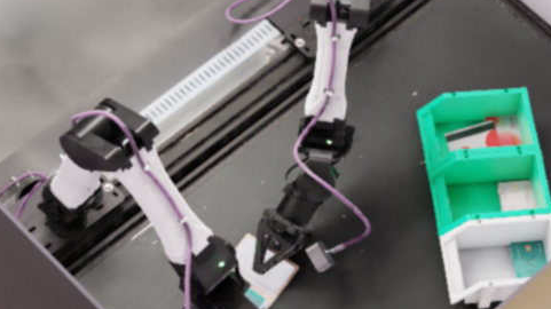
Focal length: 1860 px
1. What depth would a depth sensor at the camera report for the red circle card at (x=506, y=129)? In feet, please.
~10.3 feet
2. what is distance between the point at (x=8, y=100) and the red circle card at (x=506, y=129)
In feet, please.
~2.8 feet
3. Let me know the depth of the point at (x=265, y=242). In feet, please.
~9.8 feet
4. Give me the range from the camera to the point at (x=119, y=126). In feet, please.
~8.7 feet
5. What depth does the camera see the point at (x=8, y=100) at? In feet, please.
~10.3 feet
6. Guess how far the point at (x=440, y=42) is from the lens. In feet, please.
~10.6 feet
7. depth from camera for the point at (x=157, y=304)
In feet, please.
~9.7 feet
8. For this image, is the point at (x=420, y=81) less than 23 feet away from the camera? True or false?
True
